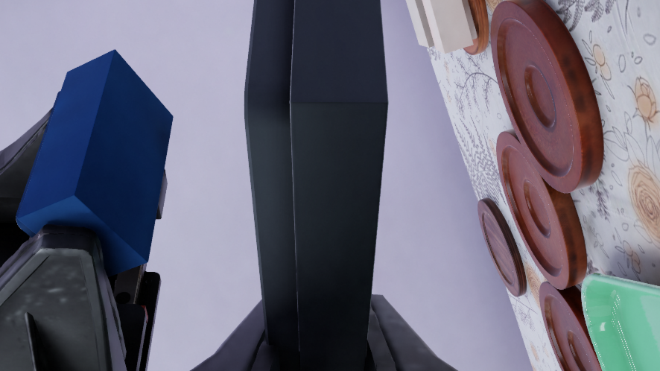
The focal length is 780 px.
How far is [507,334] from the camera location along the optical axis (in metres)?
0.807

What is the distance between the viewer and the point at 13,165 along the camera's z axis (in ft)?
0.929

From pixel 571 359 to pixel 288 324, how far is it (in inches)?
19.46

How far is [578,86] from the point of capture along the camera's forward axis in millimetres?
367

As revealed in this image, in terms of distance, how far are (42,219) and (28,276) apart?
0.053 feet

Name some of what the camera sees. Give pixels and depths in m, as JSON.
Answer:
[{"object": "dark brown coaster", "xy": [504, 251], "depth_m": 0.660}, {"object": "dark base plate", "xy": [301, 98], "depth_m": 0.073}, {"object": "blue toy brick", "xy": [98, 191], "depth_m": 0.211}, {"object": "pale pink block", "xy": [457, 27], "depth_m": 0.492}]

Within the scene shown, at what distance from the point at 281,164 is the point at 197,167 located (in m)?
0.703

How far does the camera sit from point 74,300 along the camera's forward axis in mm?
221

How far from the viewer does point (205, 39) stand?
2.503 feet

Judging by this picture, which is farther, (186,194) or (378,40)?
(186,194)

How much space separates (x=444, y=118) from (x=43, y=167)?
1.975ft

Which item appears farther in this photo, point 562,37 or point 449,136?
point 449,136

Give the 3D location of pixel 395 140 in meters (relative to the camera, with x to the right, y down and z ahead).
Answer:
(0.066, -0.045, 0.782)

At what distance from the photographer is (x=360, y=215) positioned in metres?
0.085

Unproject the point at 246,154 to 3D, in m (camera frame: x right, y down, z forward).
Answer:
(-0.084, -0.031, 0.775)

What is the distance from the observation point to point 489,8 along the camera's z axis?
0.484 meters

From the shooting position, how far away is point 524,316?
2.320 ft

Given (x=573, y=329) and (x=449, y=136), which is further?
(x=449, y=136)
